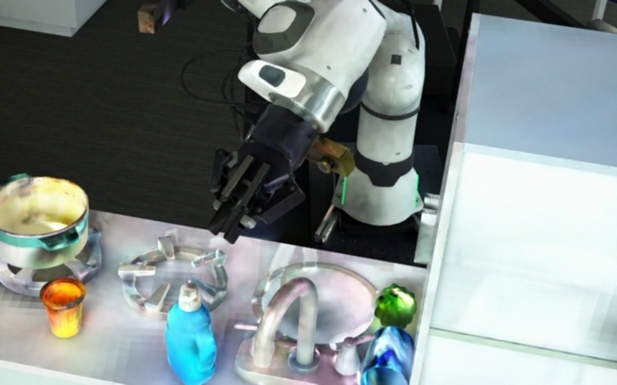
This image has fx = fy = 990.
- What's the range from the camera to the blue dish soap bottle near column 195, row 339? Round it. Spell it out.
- one hundred six centimetres
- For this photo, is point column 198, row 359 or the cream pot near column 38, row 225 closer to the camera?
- point column 198, row 359
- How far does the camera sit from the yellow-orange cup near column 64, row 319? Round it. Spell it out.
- one hundred fourteen centimetres
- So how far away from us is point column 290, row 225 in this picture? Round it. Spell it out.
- two hundred four centimetres
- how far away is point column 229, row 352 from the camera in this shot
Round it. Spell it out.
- one hundred sixteen centimetres
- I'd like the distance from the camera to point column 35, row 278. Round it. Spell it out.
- one hundred twenty-four centimetres
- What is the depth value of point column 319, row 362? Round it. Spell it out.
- one hundred twelve centimetres
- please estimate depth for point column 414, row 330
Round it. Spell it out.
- one hundred twenty-one centimetres
